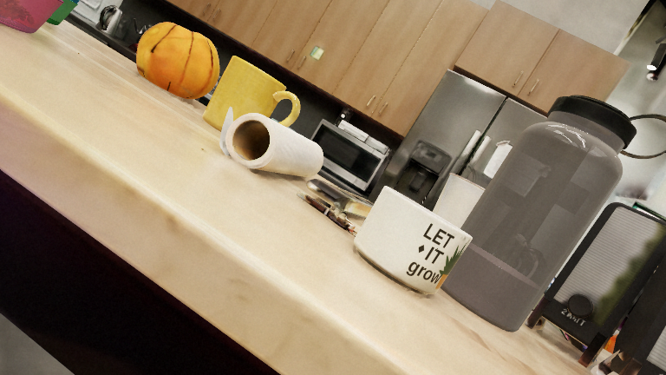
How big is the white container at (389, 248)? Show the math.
Real size ≈ 7.5 cm
Edges: (366, 218), (451, 269)
Size in pixels = √((451 − 366)² + (269 − 218)²) = 99 px
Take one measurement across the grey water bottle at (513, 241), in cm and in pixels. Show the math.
Real size ≈ 19.0 cm
Edges: (469, 309), (593, 122)
Size in pixels = √((593 − 469)² + (309 − 122)²) = 224 px
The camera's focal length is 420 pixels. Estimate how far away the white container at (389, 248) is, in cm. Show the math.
Distance = focal length × real size ÷ size in pixels = 420 × 7.5 ÷ 99 = 31.8 cm
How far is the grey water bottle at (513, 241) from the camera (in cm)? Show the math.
Distance = focal length × real size ÷ size in pixels = 420 × 19.0 ÷ 224 = 35.6 cm
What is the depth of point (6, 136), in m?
0.221
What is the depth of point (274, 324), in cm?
18.9
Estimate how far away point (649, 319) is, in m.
0.366
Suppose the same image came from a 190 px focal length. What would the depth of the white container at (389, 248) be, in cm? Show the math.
Distance = focal length × real size ÷ size in pixels = 190 × 7.5 ÷ 99 = 14.4 cm
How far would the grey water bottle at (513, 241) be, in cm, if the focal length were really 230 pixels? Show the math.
Distance = focal length × real size ÷ size in pixels = 230 × 19.0 ÷ 224 = 19.5 cm
